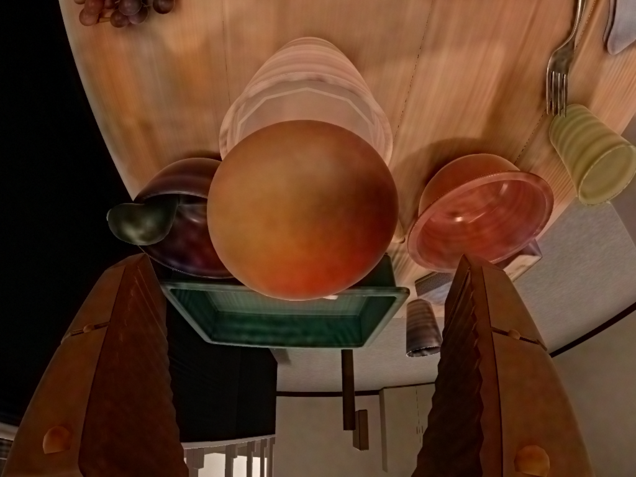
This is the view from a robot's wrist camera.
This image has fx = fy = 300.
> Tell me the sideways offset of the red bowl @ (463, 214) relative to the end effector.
right: 7.2 in
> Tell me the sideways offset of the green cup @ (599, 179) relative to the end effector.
right: 11.8 in
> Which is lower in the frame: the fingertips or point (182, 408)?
point (182, 408)
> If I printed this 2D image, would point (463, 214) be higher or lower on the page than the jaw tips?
higher
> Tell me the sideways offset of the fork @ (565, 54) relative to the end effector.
right: 8.7 in
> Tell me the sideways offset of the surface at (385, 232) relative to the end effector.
right: 1.1 in
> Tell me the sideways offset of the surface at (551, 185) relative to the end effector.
right: 12.0 in
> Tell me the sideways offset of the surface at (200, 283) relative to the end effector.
left: 5.5 in
